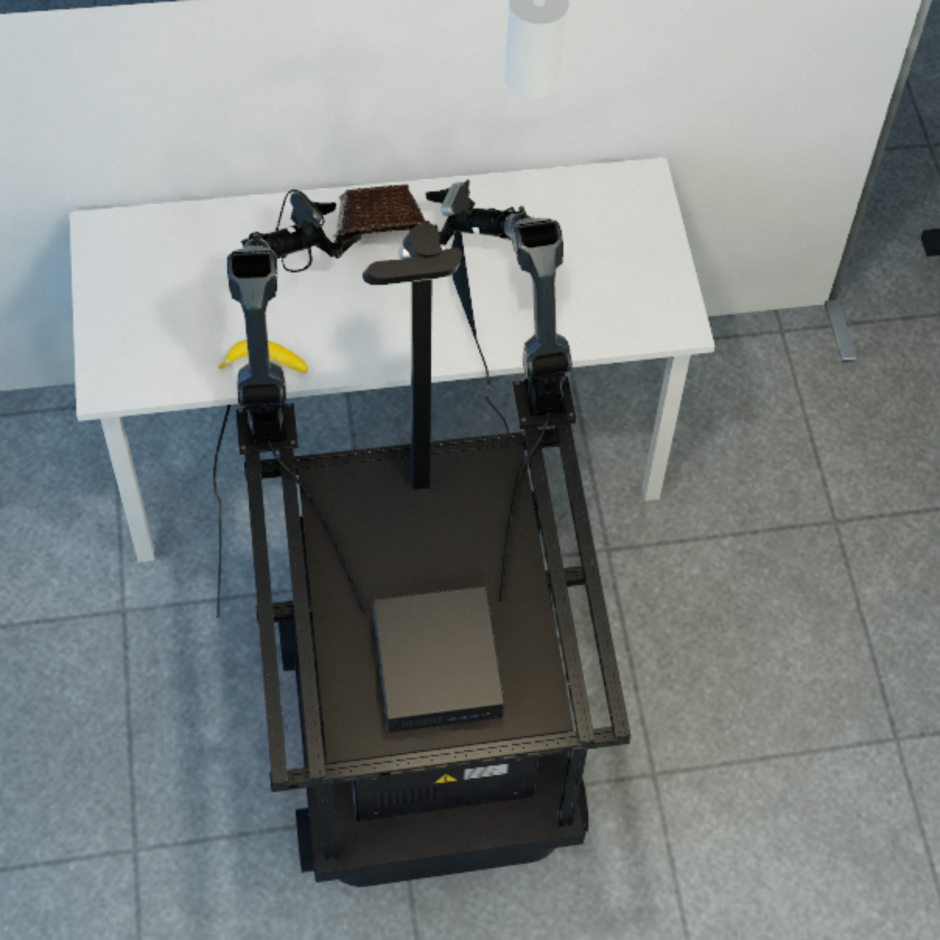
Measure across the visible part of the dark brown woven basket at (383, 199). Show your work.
Actual size: about 10.0 cm
Edges: (376, 187), (381, 231)
Size in the image = sqrt((381 - 376)^2 + (231 - 187)^2) = 44 px
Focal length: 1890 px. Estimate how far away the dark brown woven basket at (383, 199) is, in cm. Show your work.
Distance = focal length * actual size / size in the image = 1890 * 10.0 / 44 = 429.5 cm
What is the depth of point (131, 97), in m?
4.089
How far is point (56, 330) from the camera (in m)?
4.739
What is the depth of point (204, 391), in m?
4.086
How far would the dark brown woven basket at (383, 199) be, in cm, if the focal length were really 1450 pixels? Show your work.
Distance = focal length * actual size / size in the image = 1450 * 10.0 / 44 = 329.5 cm
